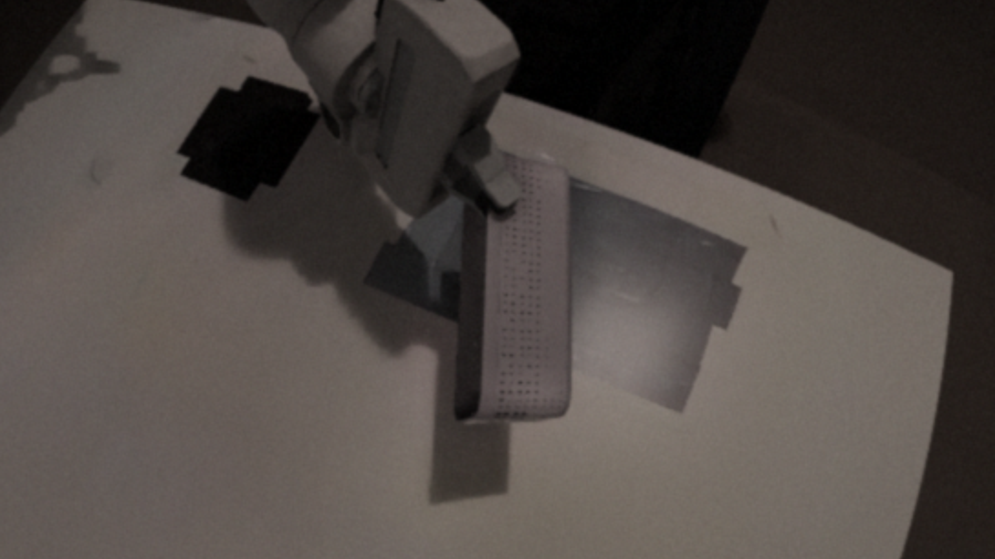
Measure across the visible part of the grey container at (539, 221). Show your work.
Actual size ≈ 16.3 cm
Edge pixels: (513, 155), (513, 421)
Apparent size = 421 − 155 = 266 px
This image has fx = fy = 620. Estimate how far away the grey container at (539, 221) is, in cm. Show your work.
Depth = focal length × actual size / apparent size = 620 × 16.3 / 266 = 38.0 cm
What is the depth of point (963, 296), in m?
1.17
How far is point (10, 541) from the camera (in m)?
0.48
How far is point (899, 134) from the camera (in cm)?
136.6
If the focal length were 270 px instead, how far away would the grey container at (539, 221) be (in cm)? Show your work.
Depth = focal length × actual size / apparent size = 270 × 16.3 / 266 = 16.5 cm
